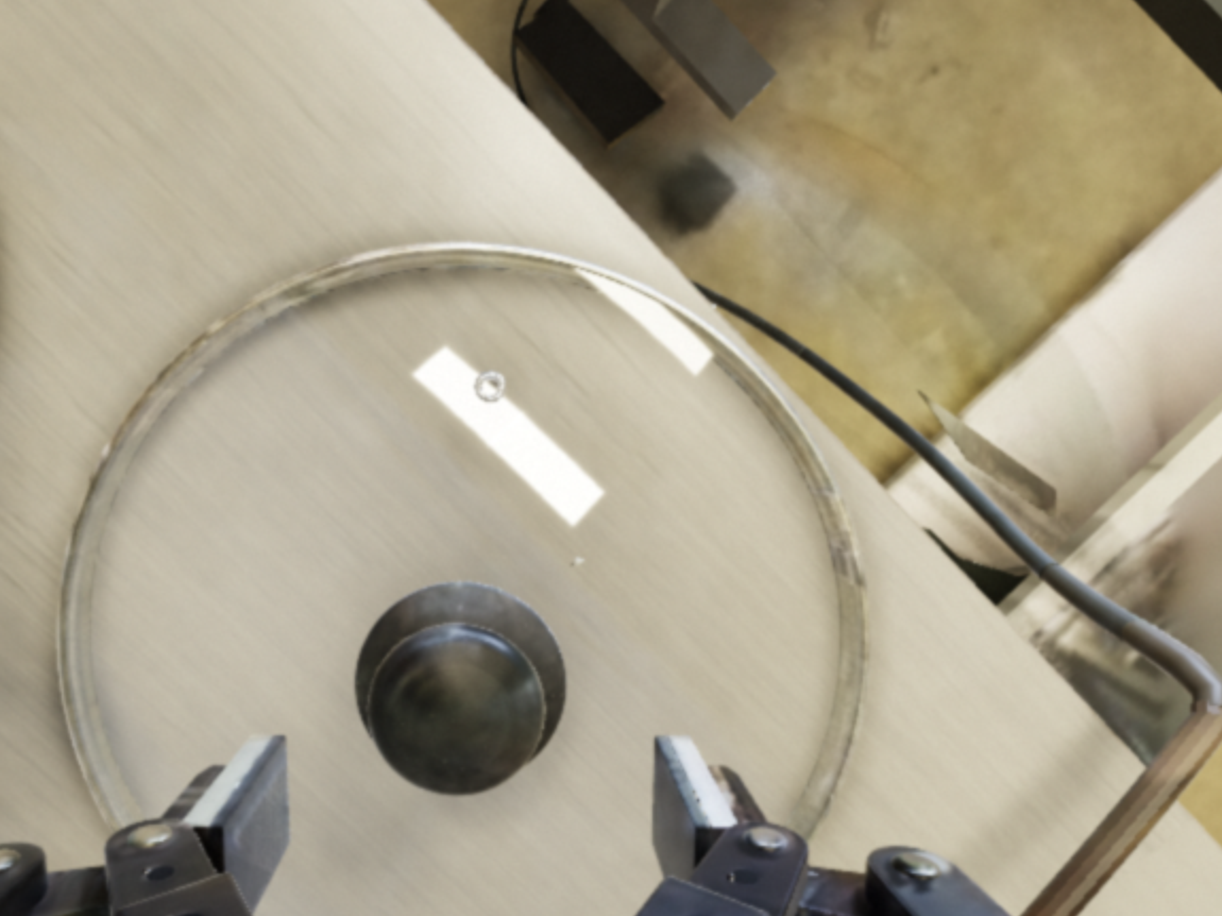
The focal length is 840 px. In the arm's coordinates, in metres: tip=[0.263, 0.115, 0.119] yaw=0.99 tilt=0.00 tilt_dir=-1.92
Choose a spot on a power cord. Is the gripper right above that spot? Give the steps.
Power cord: pixel (1214, 725)
Where the gripper would land: (479, 707)
Error right in the image ≈ 0.203 m
Error up in the image ≈ -0.014 m
Image right, in the arm's axes = (cos(yaw), sin(yaw)) = (cos(0.99), sin(0.99)) = (0.549, 0.836)
Image up, in the arm's axes = (-sin(yaw), cos(yaw)) = (-0.836, 0.549)
Move = error right * image right + error up * image up = 0.203 * (0.549, 0.836) + (-0.014) * (-0.836, 0.549) = (0.123, 0.162) m
Target = tip + move = (0.263, 0.115) + (0.123, 0.162) = (0.386, 0.277) m
Length of the move = sqrt(0.123^2 + 0.162^2) = 0.203 m
Lined up (within 0.02 m)? 0.203 >= 0.02, so no
